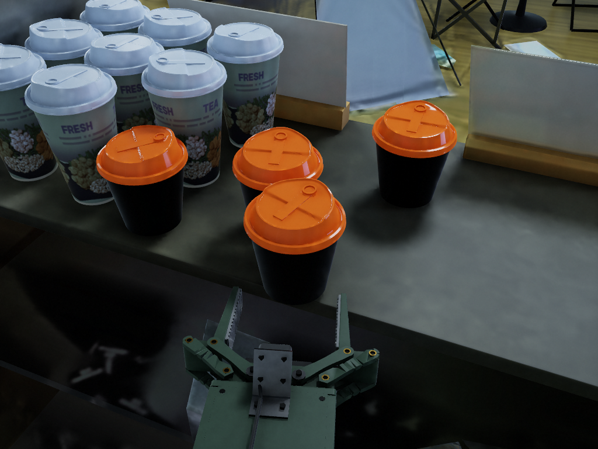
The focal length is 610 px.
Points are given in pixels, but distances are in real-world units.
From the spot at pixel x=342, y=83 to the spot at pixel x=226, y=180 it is 0.207 m.
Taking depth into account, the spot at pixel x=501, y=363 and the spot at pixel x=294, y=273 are 0.198 m apart.
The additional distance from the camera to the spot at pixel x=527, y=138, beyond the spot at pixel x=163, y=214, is 0.102 m.
